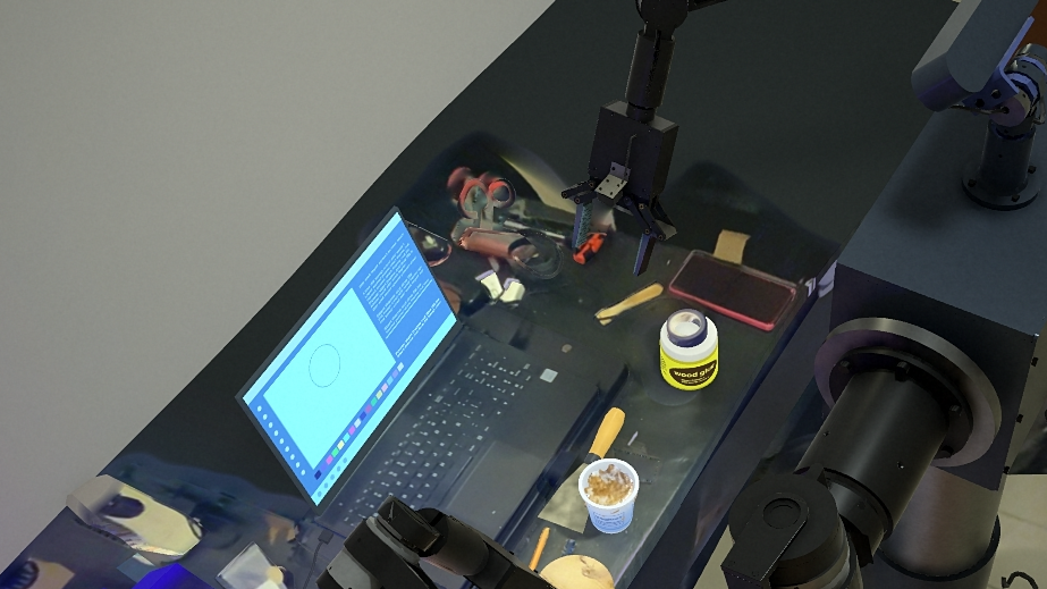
[request] Judging by the image, how wide do you think the plastic cup near (611, 477) is?
Options: 0.04 m | 0.02 m | 0.07 m
[reply] 0.07 m
[request] I'm curious how long the phone is.
Options: 0.04 m | 0.10 m | 0.06 m | 0.17 m
[reply] 0.17 m
